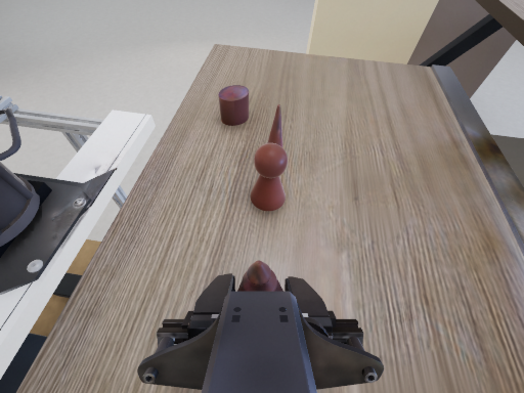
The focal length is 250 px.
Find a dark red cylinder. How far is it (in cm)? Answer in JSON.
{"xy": [237, 101], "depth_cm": 31.8}
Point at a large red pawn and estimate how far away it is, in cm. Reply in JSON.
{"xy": [263, 192], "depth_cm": 25.1}
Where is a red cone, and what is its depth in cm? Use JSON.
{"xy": [274, 134], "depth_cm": 27.2}
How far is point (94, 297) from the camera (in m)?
0.209
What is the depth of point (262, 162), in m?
0.217
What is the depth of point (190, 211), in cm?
26.2
